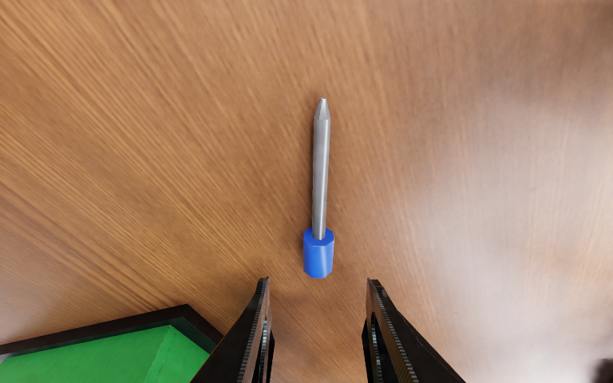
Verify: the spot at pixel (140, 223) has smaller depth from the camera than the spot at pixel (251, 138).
nope
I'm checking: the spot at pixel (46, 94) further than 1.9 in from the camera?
yep
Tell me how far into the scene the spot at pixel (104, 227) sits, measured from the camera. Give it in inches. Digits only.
5.3
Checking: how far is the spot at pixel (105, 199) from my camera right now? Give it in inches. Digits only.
4.9
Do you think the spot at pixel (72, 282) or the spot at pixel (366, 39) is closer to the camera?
spot at pixel (366, 39)
